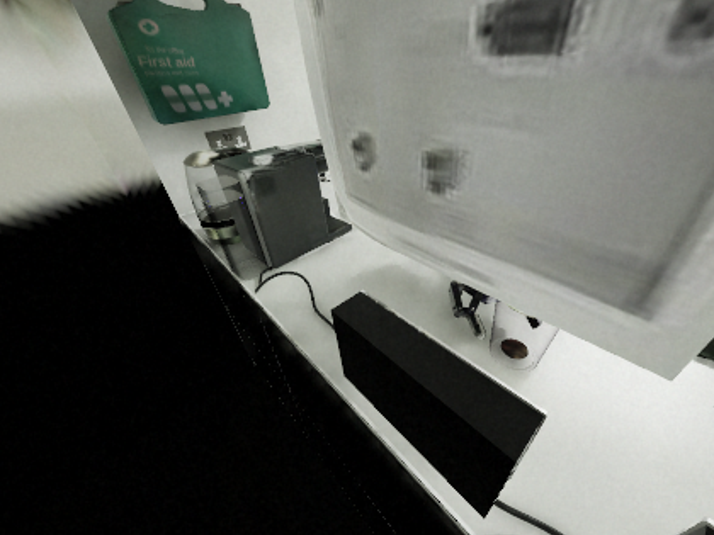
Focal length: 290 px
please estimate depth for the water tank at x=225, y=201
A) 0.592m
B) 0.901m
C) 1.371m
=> A
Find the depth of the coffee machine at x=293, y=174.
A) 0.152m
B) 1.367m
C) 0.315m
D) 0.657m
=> D
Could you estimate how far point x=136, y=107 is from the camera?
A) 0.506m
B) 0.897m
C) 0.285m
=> B
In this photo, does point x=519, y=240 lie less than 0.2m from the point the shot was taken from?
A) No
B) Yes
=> B
